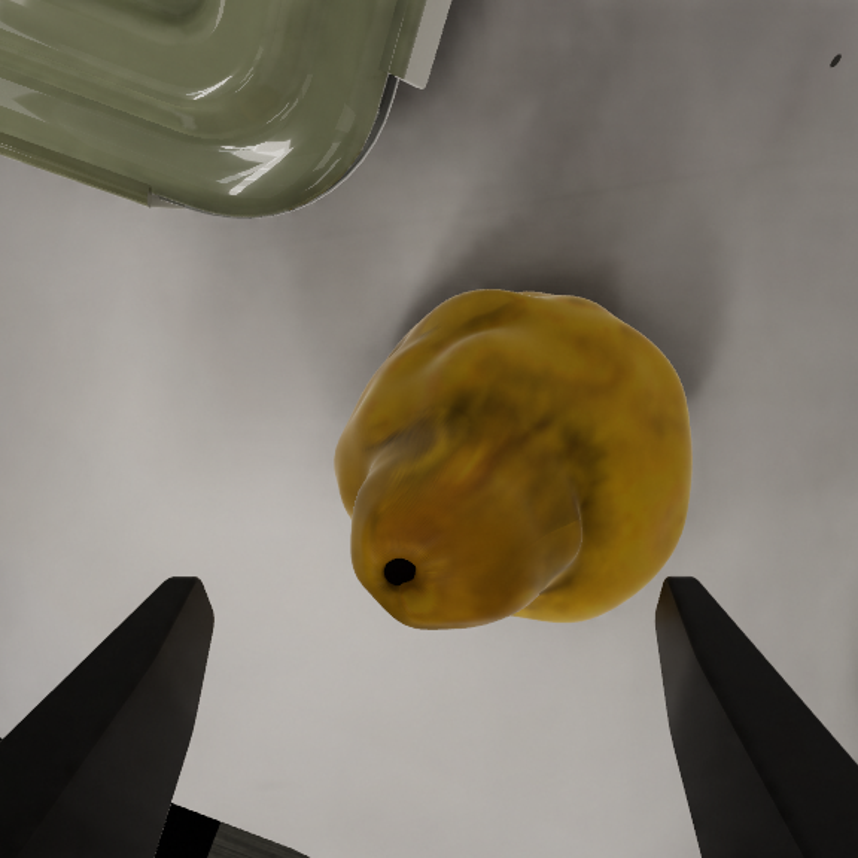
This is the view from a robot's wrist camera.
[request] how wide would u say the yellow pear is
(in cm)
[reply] About 6.7 cm.
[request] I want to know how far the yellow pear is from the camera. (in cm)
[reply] I'd say 10.3 cm.
